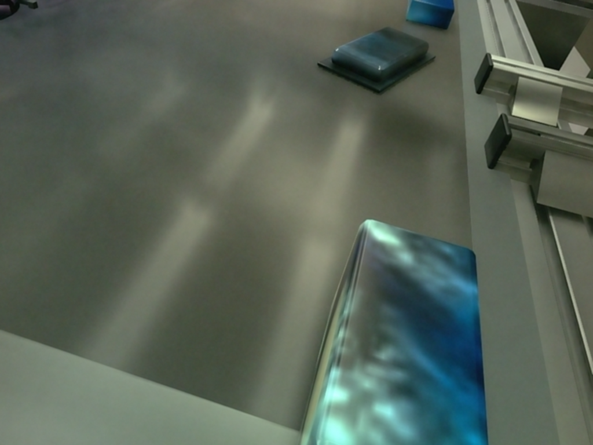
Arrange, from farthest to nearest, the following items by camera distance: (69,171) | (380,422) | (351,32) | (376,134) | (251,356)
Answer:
(351,32)
(376,134)
(69,171)
(251,356)
(380,422)

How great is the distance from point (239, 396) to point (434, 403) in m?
0.073

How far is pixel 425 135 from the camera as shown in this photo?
304mm

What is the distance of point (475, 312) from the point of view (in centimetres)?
12.5

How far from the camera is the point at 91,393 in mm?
143

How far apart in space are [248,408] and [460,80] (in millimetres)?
344

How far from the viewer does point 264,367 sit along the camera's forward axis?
0.523 ft

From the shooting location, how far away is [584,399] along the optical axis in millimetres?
185

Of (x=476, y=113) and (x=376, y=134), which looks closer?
(x=376, y=134)

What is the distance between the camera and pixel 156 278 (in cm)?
18.0

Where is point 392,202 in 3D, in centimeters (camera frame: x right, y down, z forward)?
(5.4, -1.1, 24.3)

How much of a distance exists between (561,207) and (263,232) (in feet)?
0.592

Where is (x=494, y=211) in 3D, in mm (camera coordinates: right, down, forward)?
(114, -7, 251)

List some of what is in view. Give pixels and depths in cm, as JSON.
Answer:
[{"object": "dark rectangular block", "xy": [383, 53], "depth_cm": 36.2}]

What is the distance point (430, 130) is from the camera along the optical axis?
0.311 meters

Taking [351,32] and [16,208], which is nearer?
[16,208]

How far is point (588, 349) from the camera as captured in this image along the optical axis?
7.61 inches

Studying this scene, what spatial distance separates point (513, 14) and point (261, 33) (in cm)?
41.0
